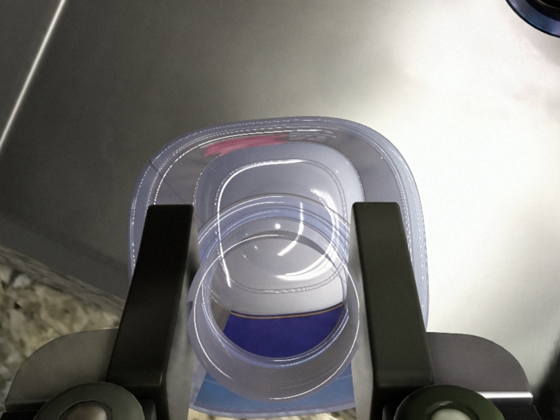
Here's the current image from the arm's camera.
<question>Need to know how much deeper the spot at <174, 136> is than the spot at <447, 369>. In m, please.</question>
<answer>about 0.379 m</answer>
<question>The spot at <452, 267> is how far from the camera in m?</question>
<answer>about 0.470 m</answer>
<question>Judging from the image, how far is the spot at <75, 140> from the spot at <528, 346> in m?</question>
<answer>about 0.322 m</answer>
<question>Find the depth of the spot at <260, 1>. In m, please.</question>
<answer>about 0.463 m</answer>
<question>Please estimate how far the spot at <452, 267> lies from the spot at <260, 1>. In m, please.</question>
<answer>about 0.211 m</answer>
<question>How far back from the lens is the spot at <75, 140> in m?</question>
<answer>about 0.466 m</answer>
